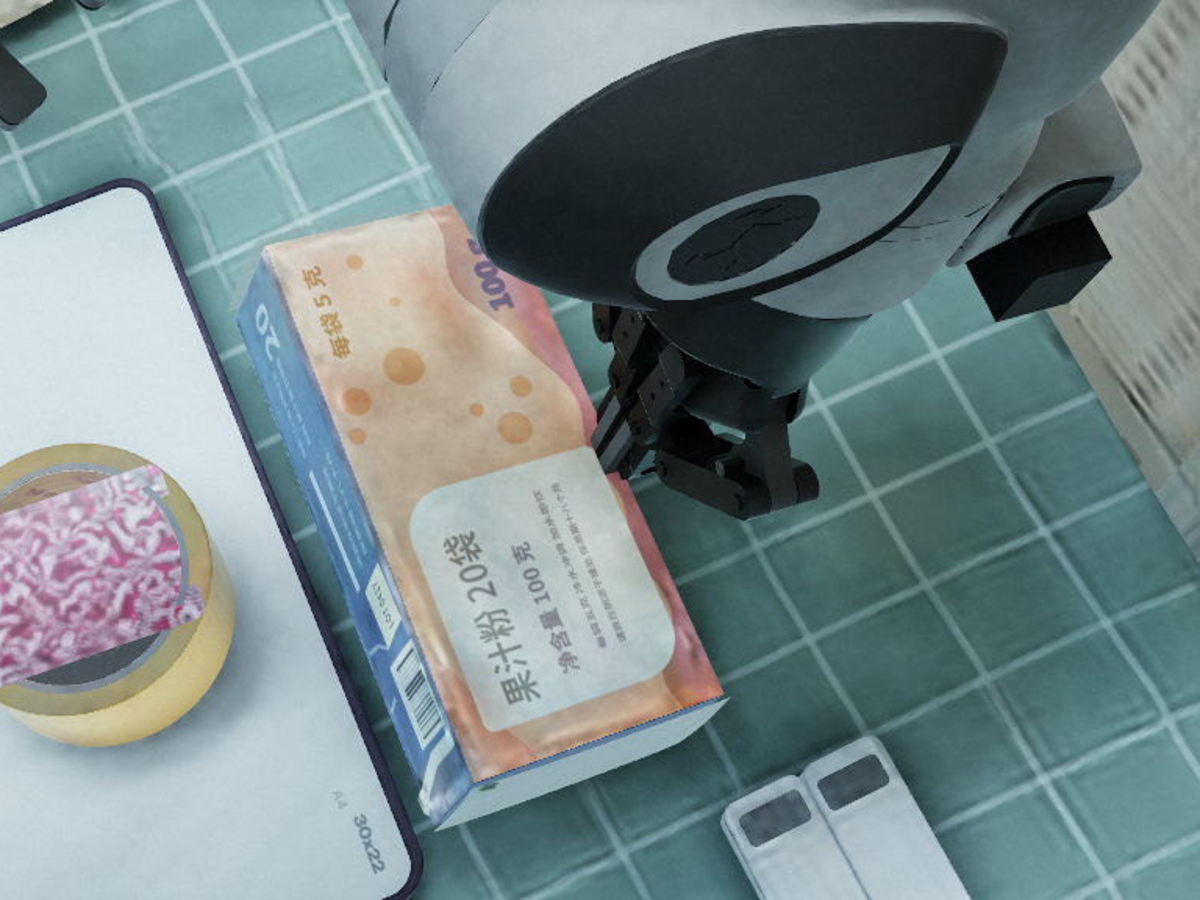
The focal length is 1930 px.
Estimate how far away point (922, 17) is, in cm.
36.7
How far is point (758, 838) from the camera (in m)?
0.65
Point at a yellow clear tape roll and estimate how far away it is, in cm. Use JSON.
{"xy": [186, 677], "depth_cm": 65.5}
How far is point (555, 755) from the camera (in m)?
0.62
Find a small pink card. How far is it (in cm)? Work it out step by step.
Position in the image: (47, 610)
Opposite edges: (31, 504), (83, 657)
Apparent size = sqrt((83 - 31)^2 + (657 - 504)^2) = 162 px
Actual size: about 5.7 cm
Depth = focal length * actual size / apparent size = 1930 * 5.7 / 162 = 67.9 cm
